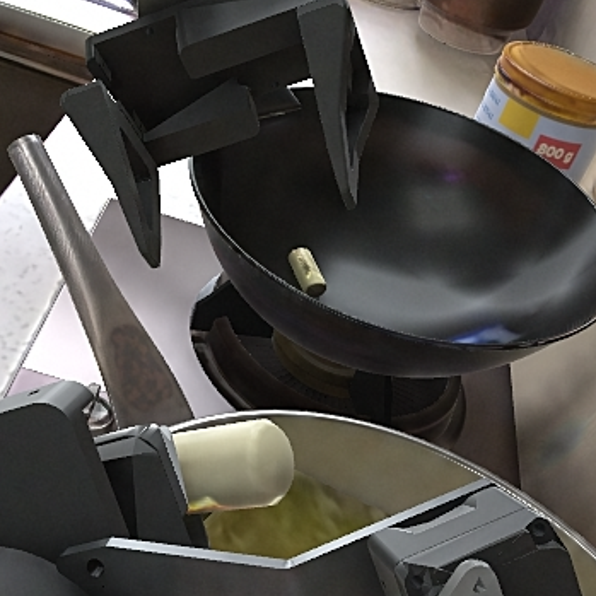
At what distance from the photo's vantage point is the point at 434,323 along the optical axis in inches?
32.68

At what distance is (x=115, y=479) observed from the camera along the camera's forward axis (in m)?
0.201

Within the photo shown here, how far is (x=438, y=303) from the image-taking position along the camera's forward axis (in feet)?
2.787

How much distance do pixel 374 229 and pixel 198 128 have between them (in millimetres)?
457

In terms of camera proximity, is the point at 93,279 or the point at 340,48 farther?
the point at 93,279

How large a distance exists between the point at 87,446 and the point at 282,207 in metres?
0.699

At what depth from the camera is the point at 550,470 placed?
2.577 ft

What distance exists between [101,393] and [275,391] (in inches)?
5.07

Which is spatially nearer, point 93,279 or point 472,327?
point 93,279

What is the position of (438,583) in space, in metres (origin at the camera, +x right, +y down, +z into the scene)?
(0.021, 0.043, 0.161)

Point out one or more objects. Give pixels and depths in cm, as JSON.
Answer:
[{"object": "pale food cylinder", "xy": [224, 461], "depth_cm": 26.3}]

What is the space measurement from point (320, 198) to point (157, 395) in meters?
0.411

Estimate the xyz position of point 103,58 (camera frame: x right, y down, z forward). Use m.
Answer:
(-0.085, -0.105, 0.434)

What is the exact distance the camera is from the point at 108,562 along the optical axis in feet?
0.596

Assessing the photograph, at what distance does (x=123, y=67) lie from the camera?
441 mm

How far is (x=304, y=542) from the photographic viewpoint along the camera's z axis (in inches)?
21.65

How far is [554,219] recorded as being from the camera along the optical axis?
33.49 inches
